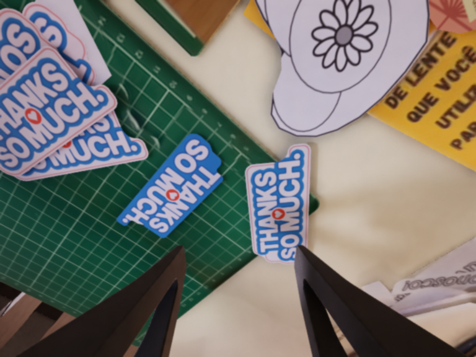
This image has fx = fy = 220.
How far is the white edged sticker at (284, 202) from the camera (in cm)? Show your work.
Physical size ≈ 3.8 cm
Edge pixels: (247, 201), (309, 204)
Apparent size = sqrt((309 - 247)^2 + (204 - 201)^2) = 62 px
Distance from the camera = focal length * physical size / apparent size = 220 * 3.8 / 62 = 13.5 cm
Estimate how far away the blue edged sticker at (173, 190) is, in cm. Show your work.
Physical size ≈ 3.2 cm
Edge pixels: (154, 174), (194, 208)
Apparent size = sqrt((194 - 154)^2 + (208 - 174)^2) = 52 px
Distance from the camera = focal length * physical size / apparent size = 220 * 3.2 / 52 = 13.5 cm
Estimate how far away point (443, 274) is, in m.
0.160
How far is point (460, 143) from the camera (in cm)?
11.8
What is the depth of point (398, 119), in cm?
11.3
